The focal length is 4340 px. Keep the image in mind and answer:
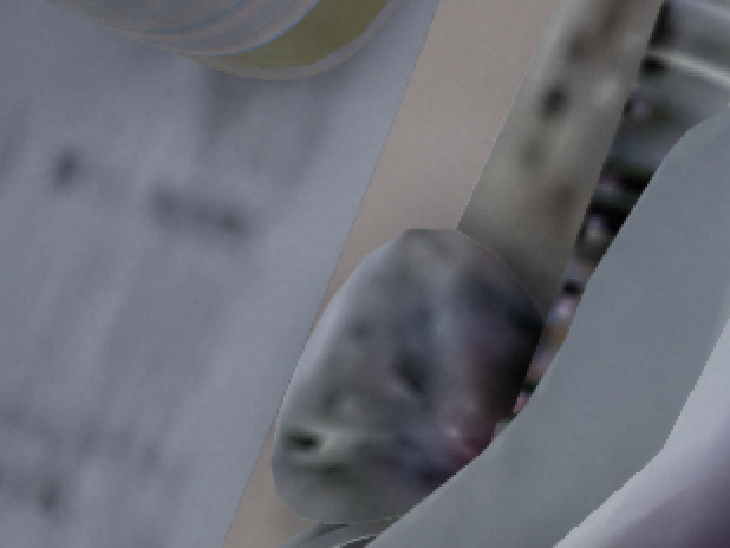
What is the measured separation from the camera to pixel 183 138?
1.637 feet

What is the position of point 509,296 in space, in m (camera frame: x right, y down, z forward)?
(0.015, 0.002, 0.464)

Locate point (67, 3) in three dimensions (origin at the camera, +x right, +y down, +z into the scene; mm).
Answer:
(-32, -29, 463)

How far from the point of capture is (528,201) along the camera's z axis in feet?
1.553

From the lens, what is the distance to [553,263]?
18.51 inches

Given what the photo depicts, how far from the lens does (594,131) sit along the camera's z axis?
18.54 inches

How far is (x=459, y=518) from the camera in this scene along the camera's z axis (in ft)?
0.907

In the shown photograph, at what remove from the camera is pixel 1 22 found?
0.516m

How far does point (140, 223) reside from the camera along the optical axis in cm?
50.0

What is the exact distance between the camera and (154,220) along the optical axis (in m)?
0.499

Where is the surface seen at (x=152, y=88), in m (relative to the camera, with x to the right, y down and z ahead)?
(-0.025, -0.021, 0.503)

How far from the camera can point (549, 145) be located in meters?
0.474
